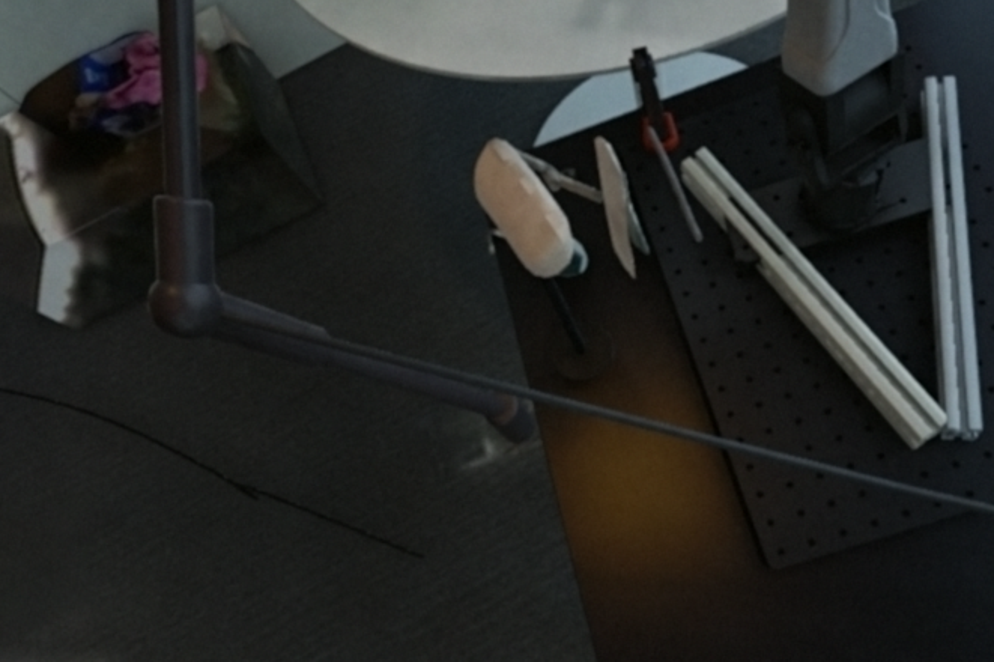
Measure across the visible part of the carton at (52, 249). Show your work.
Actual size ≈ 42.0 cm
Opposite edges: (46, 314), (64, 140)
Size in the image = sqrt((64 - 46)^2 + (314 - 140)^2) = 175 px
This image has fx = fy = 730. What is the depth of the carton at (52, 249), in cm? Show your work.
Distance = focal length * actual size / size in the image = 730 * 42.0 / 175 = 175.2 cm
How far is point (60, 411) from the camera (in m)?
1.85
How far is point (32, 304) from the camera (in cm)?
178.8
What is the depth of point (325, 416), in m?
1.70
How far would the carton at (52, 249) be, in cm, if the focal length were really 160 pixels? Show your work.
Distance = focal length * actual size / size in the image = 160 * 42.0 / 175 = 38.4 cm
